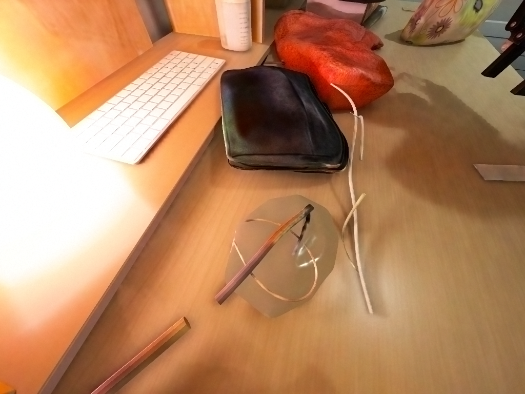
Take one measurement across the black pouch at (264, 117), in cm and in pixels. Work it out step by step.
Physical size ≈ 14.8 cm
Endpoints: (222, 116), (335, 121)
Size in the image = √((335 - 222)² + (121 - 116)²) = 113 px
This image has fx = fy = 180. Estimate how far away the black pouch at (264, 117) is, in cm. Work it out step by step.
Depth = focal length × physical size / size in the image = 180 × 14.8 / 113 = 23.6 cm
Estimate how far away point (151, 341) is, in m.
0.146
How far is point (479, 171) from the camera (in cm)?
24.5
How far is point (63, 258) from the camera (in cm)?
16.1
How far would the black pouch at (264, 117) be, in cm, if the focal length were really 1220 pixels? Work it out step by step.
Depth = focal length × physical size / size in the image = 1220 × 14.8 / 113 = 159.8 cm
